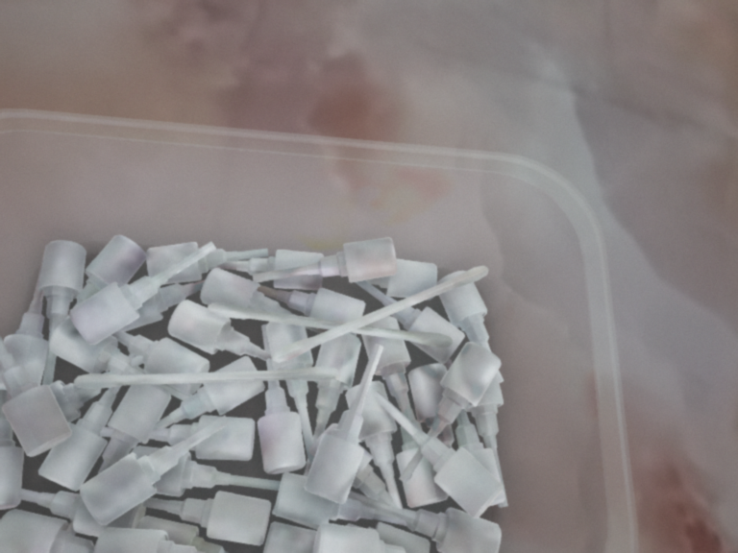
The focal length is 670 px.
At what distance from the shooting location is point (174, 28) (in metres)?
0.258

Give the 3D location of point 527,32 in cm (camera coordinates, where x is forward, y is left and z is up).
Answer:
(27.6, -6.5, 10.0)

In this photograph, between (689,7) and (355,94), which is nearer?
(355,94)

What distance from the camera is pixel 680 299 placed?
0.234 meters

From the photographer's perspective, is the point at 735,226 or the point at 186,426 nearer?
the point at 186,426

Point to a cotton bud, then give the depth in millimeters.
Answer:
[362, 321], 197 millimeters

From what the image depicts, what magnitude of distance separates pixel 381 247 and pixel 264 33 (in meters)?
0.113

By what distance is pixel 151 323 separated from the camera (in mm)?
203

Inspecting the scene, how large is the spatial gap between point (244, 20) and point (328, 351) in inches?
5.61

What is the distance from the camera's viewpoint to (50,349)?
194 millimetres

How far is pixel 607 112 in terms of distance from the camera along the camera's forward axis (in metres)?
0.263

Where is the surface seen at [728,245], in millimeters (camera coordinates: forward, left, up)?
(245, -131, 11)

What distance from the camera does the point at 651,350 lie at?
0.739 feet

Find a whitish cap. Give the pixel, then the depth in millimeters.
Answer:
(243, 516), 178 millimeters

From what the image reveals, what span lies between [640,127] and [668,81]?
0.093ft

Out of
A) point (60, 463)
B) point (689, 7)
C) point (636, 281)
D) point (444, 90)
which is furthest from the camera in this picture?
point (689, 7)

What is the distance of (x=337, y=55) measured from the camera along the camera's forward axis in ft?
0.856

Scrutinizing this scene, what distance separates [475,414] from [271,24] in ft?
0.552

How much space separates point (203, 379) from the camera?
0.618ft
